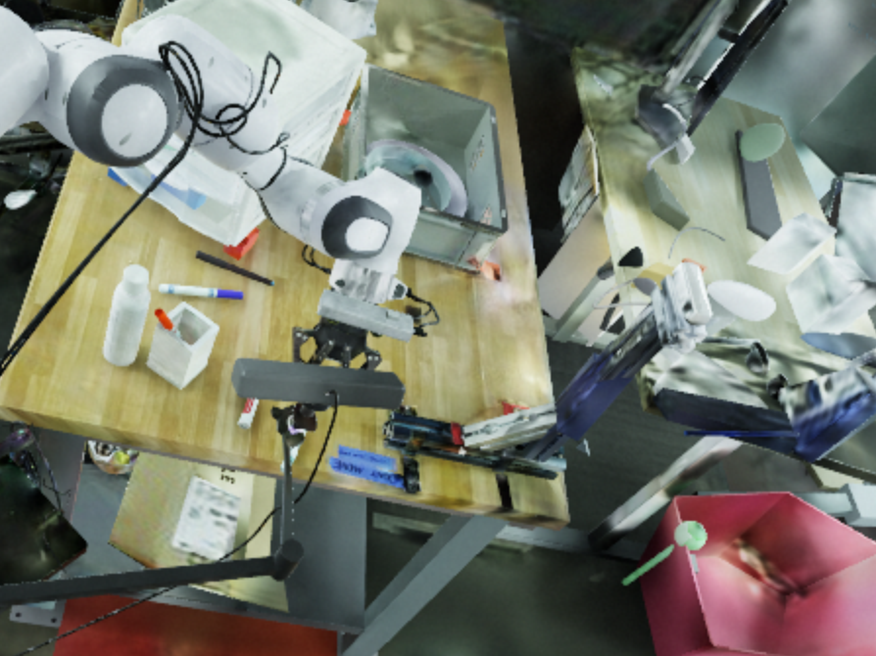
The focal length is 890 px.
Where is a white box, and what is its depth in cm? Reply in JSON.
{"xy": [171, 361], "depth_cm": 130.2}
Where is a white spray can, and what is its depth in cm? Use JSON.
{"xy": [122, 316], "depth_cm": 123.6}
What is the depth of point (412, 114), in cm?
187.3
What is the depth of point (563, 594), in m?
2.272
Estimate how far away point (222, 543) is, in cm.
173.9
